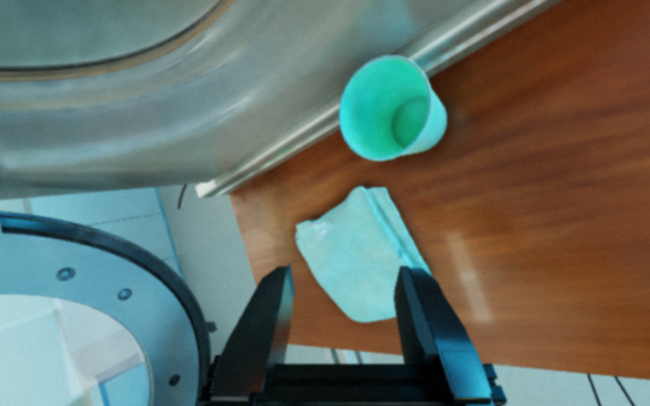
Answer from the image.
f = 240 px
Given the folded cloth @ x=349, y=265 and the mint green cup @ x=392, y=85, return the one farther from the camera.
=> The folded cloth
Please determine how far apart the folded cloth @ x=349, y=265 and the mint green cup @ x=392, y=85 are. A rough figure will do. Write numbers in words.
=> Fifteen centimetres
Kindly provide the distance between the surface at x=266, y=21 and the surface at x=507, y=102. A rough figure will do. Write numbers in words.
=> Fourteen centimetres
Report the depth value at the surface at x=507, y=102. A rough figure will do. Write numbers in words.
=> Fourteen centimetres
